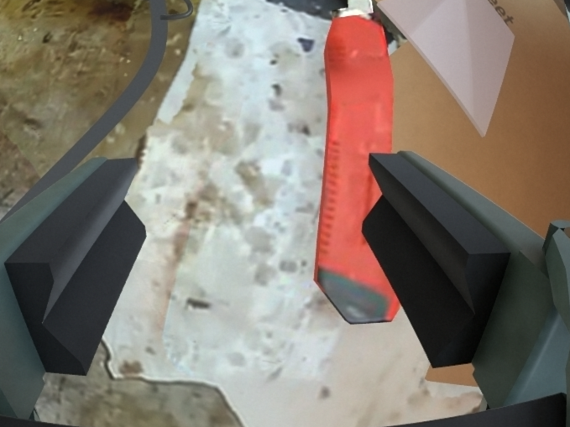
> distance from fingertips to the spot at x=466, y=88? Report lengths in m.
0.148
